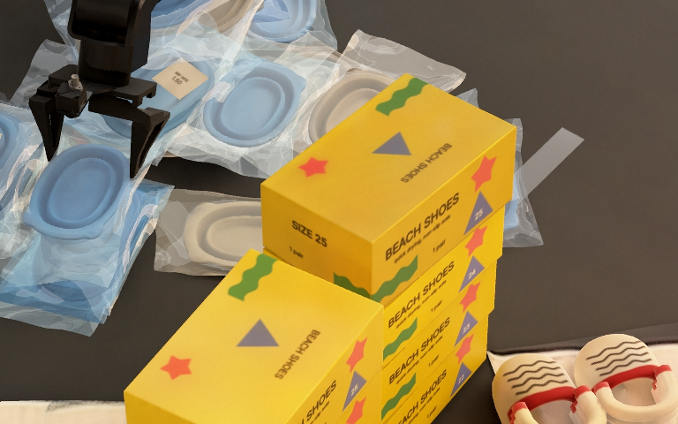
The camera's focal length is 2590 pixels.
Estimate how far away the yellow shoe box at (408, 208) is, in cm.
245.3
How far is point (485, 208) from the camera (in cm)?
246.2
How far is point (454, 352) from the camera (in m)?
2.598
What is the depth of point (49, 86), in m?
2.718
